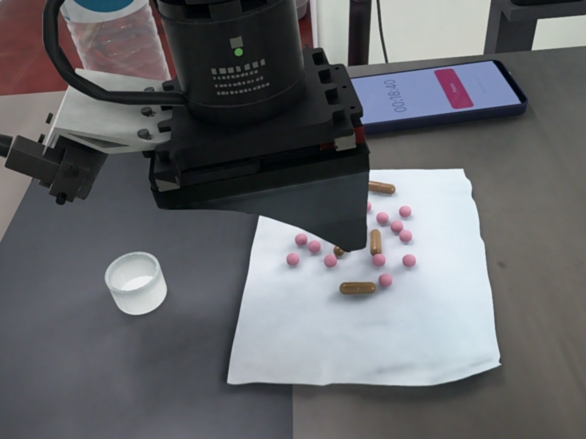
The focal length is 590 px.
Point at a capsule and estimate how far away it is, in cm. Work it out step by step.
Position in the image: (352, 290)
Edges: (338, 288), (376, 288)
Size in the image = 376 − 338 = 38 px
Physical size ≈ 2.1 cm
Distance = focal length × physical size ÷ size in the image = 590 × 2.1 ÷ 38 = 32.6 cm
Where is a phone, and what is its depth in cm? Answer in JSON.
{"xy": [466, 102], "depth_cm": 45.9}
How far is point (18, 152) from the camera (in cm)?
25.7
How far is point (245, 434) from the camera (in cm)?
28.3
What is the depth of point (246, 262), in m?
0.367
